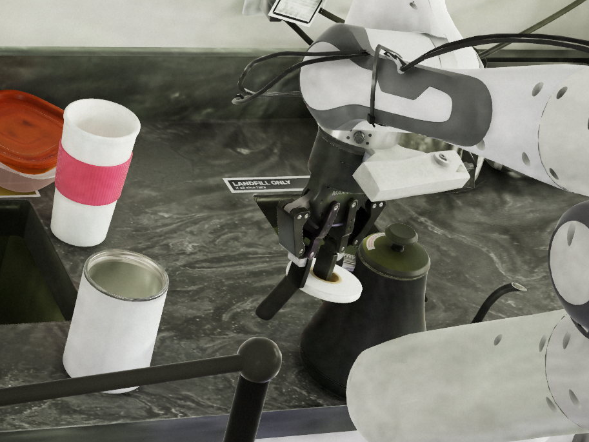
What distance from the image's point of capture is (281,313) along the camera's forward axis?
2564 mm

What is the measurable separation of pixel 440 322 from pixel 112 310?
0.50 metres

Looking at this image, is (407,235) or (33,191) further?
(33,191)

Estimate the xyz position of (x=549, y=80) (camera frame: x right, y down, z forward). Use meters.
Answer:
(0.218, -0.120, 1.858)

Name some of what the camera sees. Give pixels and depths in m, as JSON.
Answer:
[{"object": "white mug", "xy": [115, 328], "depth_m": 2.307}, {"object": "white cup", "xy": [86, 159], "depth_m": 2.509}]

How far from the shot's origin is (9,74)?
2746 mm

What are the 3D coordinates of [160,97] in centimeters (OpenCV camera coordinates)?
(-17.6, -16.3, 285.9)

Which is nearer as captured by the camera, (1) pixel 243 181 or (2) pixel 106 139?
(2) pixel 106 139

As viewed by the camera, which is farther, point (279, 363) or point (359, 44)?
point (359, 44)

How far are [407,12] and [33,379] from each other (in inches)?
23.52

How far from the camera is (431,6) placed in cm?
208.7

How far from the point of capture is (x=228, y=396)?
2.40 metres

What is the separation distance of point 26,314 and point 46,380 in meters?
0.40

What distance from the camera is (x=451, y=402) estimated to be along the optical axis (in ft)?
6.38

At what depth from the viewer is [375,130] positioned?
2.05 m

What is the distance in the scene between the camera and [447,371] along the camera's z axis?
1.95 metres

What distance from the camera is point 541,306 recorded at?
2711 mm

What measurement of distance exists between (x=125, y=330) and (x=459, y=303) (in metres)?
0.53
